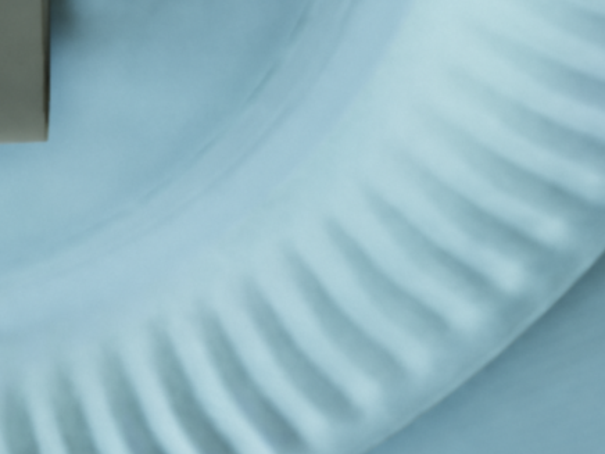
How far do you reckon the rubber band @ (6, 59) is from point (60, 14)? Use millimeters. 19
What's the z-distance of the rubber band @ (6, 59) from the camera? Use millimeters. 184
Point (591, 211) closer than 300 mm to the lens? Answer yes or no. yes
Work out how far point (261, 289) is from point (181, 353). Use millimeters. 15
